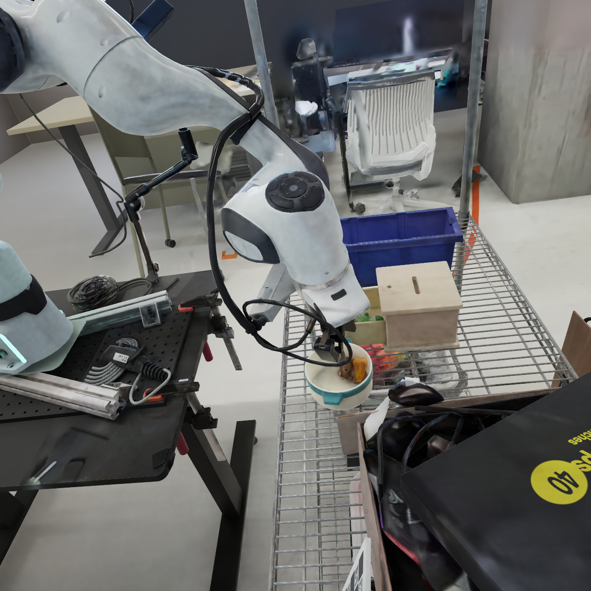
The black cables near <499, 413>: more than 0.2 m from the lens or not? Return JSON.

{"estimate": true}

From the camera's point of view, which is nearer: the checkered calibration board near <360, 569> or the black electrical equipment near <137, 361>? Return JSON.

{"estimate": "checkered calibration board"}

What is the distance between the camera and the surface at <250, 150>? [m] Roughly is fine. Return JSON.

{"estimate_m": 0.64}

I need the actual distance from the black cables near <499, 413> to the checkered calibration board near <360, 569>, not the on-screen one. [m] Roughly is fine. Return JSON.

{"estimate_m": 0.24}

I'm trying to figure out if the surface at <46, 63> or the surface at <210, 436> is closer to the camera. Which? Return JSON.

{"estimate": "surface at <46, 63>"}

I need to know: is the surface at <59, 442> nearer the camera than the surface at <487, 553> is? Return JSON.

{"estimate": false}

